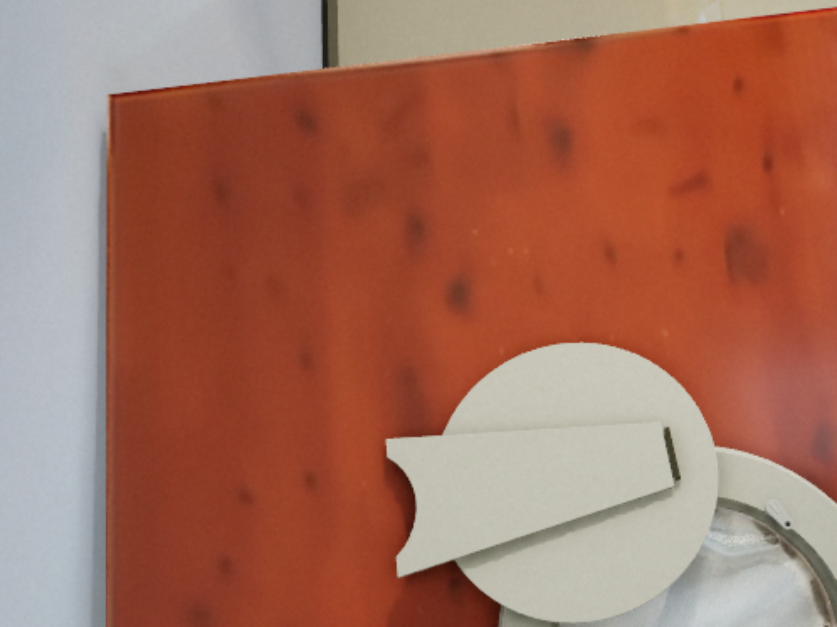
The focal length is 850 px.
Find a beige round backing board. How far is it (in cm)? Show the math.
Position in the image: (558, 523)
Edge pixels: (415, 496), (717, 470)
Span in the image = √((717 - 415)² + (496 - 470)²) = 303 px
Physical span ≈ 18.3 cm
Depth = focal length × physical span / span in the image = 850 × 18.3 / 303 = 51.3 cm
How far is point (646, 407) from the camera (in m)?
0.523
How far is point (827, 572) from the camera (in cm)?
50.5
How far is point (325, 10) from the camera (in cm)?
140.2
